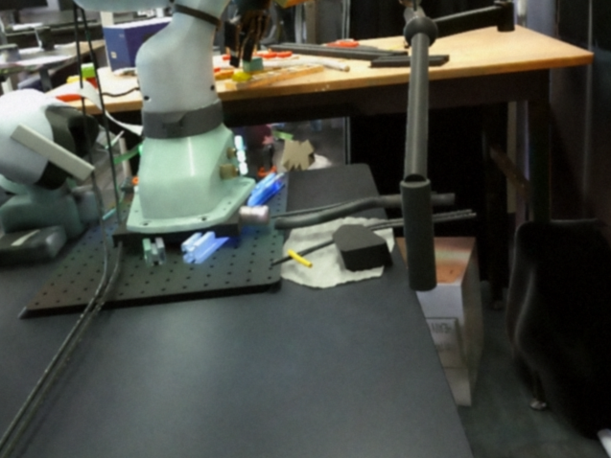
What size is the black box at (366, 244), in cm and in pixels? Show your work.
True span: about 5.9 cm
Opposite edges: (338, 254), (384, 239)
Apparent span = sqrt((384 - 338)^2 + (254 - 239)^2) = 48 px
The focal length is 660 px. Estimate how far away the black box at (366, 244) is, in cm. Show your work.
Distance = focal length * true span / apparent span = 660 * 5.9 / 48 = 81.1 cm
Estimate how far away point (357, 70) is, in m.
1.390
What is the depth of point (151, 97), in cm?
92.1
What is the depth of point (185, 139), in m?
0.914
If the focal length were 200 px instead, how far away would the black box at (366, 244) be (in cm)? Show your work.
Distance = focal length * true span / apparent span = 200 * 5.9 / 48 = 24.6 cm
